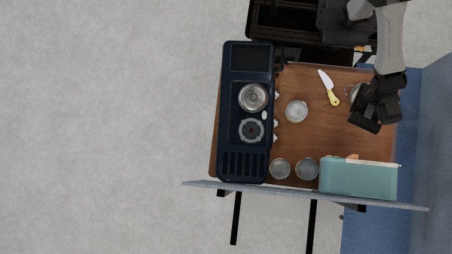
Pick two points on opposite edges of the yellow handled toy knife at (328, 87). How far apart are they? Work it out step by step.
Physical size ≈ 12.3 cm
Endpoints: (322, 71), (336, 105)
Size in the image = √((336 - 322)² + (105 - 71)²) = 37 px
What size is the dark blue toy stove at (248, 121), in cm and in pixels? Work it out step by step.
Physical size ≈ 46.4 cm
Endpoints: (245, 184), (254, 41)
Size in the image = √((254 - 245)² + (184 - 41)²) = 143 px
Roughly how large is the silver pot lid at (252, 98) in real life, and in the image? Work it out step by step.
Physical size ≈ 9.4 cm
Endpoints: (238, 98), (268, 98)
Size in the image = 268 - 238 = 30 px
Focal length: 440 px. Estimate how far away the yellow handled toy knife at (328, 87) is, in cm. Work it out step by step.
Distance from the camera = focal length × physical size / size in the image = 440 × 12.3 / 37 = 146.3 cm
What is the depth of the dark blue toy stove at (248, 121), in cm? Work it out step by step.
Distance from the camera = focal length × physical size / size in the image = 440 × 46.4 / 143 = 142.8 cm
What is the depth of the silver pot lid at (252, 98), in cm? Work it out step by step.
Distance from the camera = focal length × physical size / size in the image = 440 × 9.4 / 30 = 137.9 cm
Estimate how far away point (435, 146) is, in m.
1.471
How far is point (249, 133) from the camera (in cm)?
138.4
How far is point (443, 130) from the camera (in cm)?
142.6
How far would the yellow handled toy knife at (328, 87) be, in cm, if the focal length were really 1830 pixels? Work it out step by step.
Distance from the camera = focal length × physical size / size in the image = 1830 × 12.3 / 37 = 608.4 cm
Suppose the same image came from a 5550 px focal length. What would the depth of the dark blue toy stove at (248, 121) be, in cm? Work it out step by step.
Distance from the camera = focal length × physical size / size in the image = 5550 × 46.4 / 143 = 1800.8 cm
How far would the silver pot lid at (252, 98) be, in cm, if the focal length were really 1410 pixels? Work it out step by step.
Distance from the camera = focal length × physical size / size in the image = 1410 × 9.4 / 30 = 441.8 cm
